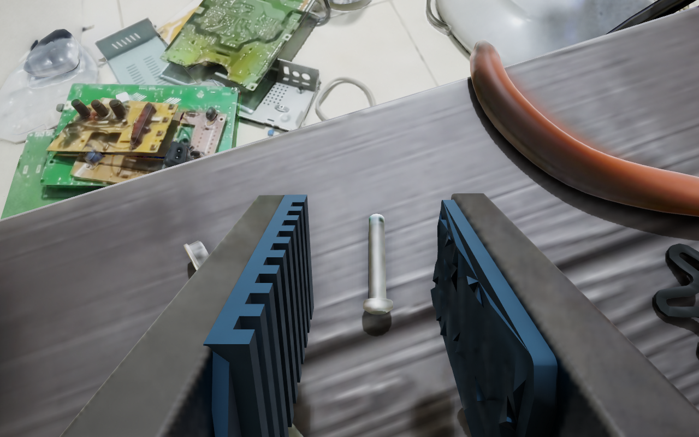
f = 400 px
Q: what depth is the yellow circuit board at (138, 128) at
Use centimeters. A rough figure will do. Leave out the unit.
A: 52
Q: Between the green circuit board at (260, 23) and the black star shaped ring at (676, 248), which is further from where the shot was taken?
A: green circuit board
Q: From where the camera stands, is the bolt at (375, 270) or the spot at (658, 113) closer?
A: bolt at (375, 270)
